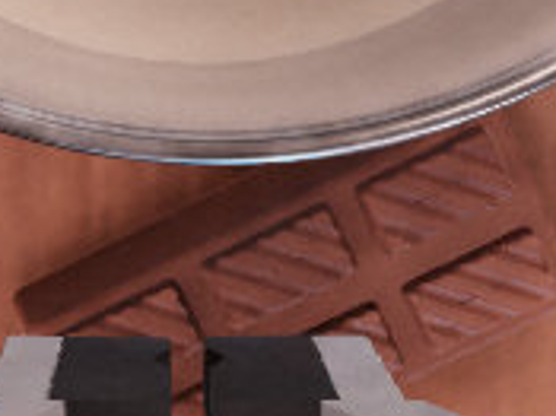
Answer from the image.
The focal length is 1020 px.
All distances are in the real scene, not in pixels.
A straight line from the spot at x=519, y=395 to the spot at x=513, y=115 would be 3.8 cm long.
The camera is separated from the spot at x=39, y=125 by 8.2 cm.
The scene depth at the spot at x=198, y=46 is 11.9 cm.
